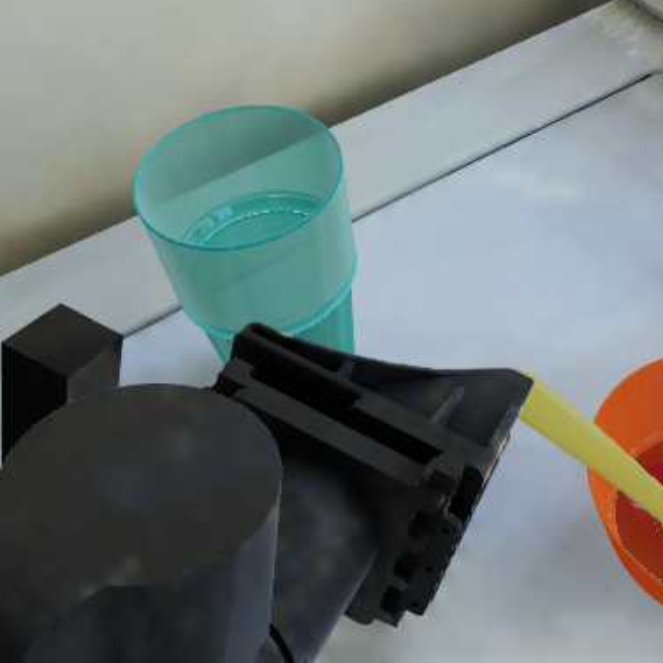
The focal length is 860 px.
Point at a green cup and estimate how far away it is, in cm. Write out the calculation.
Pixel: (271, 250)
Endpoints: (155, 250), (351, 222)
Size in the image = sqrt((351 - 155)^2 + (250 - 222)^2) = 198 px
Physical size: about 8.0 cm
Distance = focal length * physical size / size in the image = 860 * 8.0 / 198 = 34.7 cm
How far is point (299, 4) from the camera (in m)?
0.59
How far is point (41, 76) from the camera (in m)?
0.52
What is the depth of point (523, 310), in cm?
47.6
